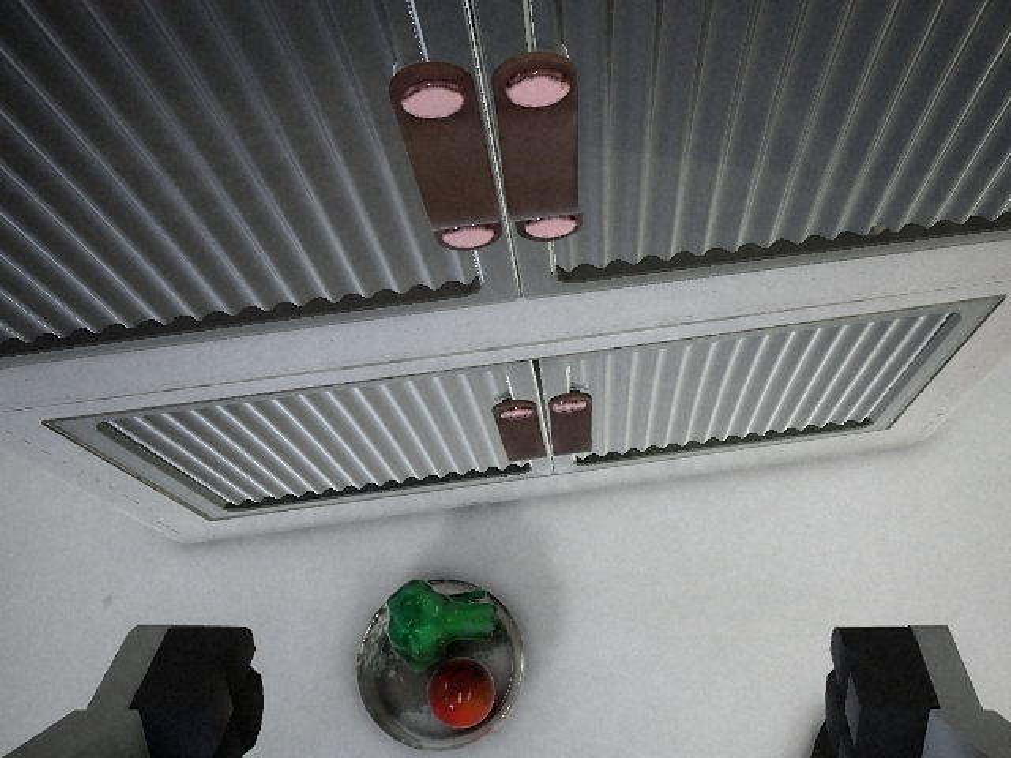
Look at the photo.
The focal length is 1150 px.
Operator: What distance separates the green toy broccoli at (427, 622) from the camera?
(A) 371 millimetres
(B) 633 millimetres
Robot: B
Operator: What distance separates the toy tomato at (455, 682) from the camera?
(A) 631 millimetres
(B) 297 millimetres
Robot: A
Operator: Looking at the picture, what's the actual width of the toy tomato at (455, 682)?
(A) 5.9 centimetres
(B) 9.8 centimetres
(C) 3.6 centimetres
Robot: C
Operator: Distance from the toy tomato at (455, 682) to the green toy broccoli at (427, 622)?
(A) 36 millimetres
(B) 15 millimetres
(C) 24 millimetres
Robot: A
